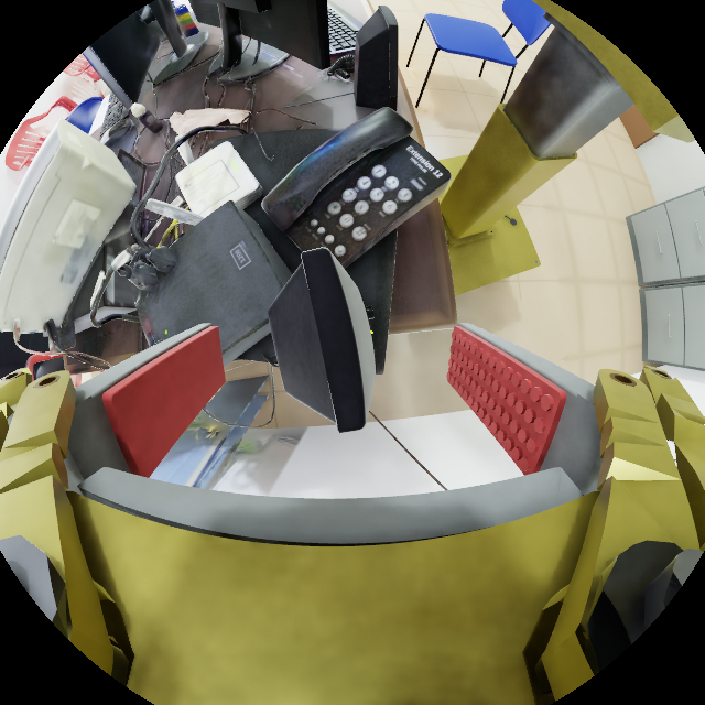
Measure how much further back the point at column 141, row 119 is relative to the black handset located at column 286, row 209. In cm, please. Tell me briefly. 6.3 cm, approximately.
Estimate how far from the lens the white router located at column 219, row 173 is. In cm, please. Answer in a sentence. It's 29.4 cm away.
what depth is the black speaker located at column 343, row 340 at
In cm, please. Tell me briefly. Looks like 12.6 cm.
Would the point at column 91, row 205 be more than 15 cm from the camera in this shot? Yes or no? yes
